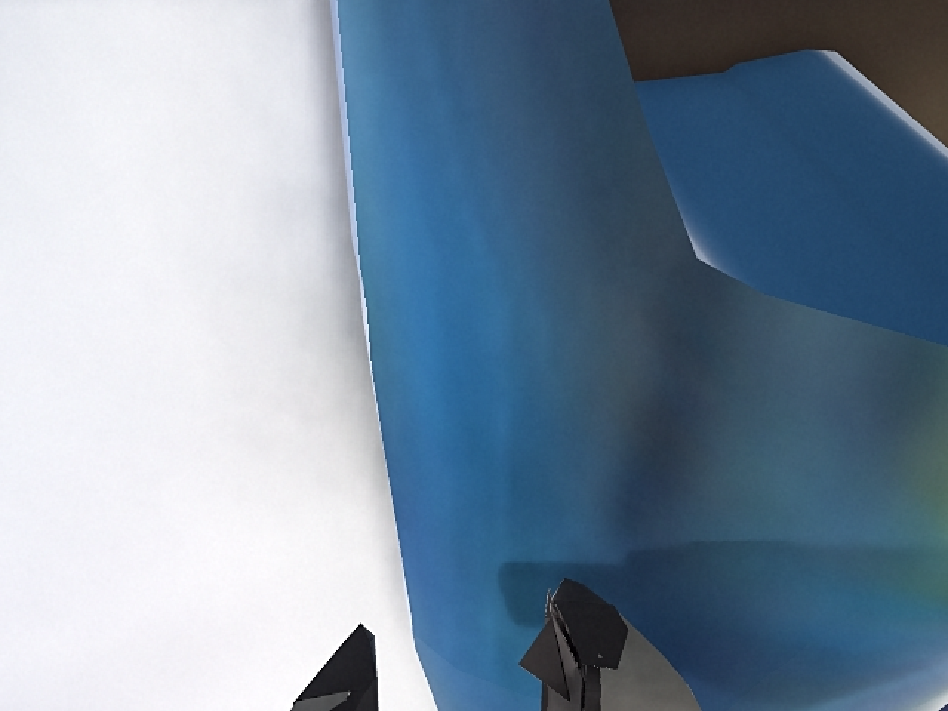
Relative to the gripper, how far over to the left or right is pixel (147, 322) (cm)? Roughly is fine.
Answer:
left 7 cm
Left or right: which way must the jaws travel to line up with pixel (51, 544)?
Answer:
left
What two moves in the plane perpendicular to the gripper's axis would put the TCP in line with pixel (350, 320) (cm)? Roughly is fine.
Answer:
left 2 cm, up 7 cm
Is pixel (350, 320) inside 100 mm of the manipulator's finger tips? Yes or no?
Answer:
yes
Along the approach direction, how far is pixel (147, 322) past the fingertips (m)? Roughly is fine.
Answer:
0.01 m
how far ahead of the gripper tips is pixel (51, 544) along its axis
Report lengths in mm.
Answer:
17 mm
